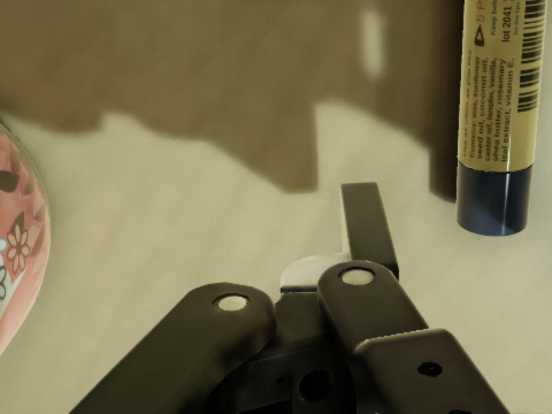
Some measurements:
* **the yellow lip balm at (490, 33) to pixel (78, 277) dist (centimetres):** 11.0
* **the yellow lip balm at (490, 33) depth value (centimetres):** 16.3
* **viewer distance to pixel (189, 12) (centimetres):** 17.8
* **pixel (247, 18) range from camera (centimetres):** 17.9
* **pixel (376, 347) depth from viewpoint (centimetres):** 10.2
